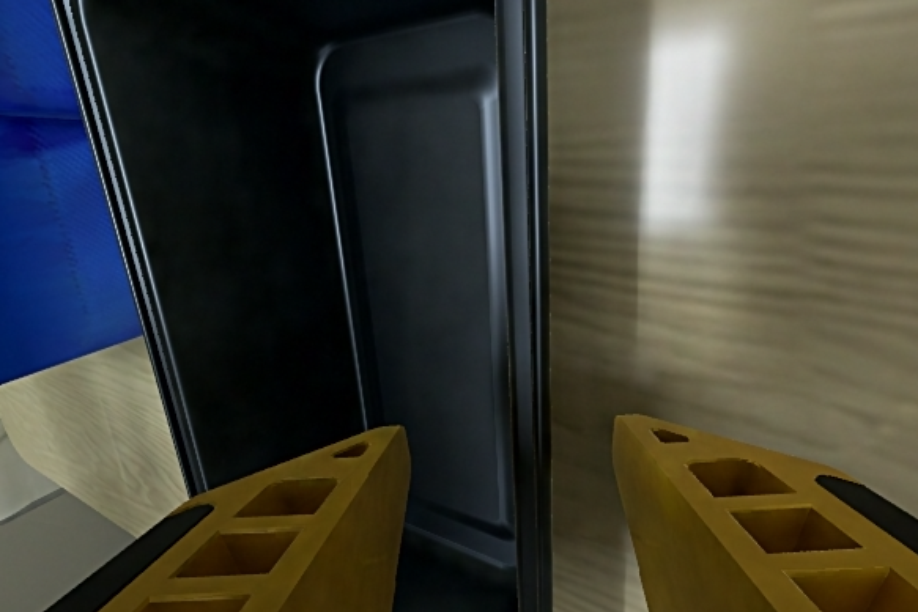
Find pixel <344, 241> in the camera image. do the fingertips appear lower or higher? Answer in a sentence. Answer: The fingertips are lower in the camera image.
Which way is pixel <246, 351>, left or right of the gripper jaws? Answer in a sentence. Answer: In this image, pixel <246, 351> sits on the gripper's left.
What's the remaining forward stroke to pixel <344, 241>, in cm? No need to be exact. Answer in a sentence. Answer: Only counting the approach direction, pixel <344, 241> is forward of the fingertip plane by 8 cm.
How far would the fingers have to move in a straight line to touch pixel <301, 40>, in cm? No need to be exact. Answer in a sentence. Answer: Right now, pixel <301, 40> is 14 cm from the gripper tips.
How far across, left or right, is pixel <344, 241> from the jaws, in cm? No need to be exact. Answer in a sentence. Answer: To line the gripper up with pixel <344, 241>, it needs to move 6 cm to the left.
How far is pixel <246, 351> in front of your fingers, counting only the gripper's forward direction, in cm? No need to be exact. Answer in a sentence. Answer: For the fingertips to be even with pixel <246, 351>, the arm must advance 5 cm.
